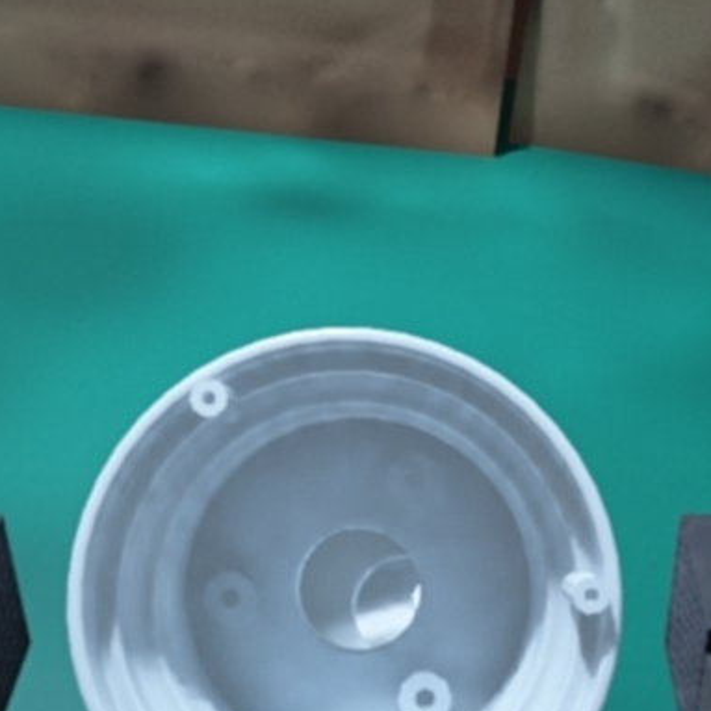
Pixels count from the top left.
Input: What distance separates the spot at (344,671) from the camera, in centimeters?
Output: 16.7
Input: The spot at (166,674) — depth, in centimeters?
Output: 15.6
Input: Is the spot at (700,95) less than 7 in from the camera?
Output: No.
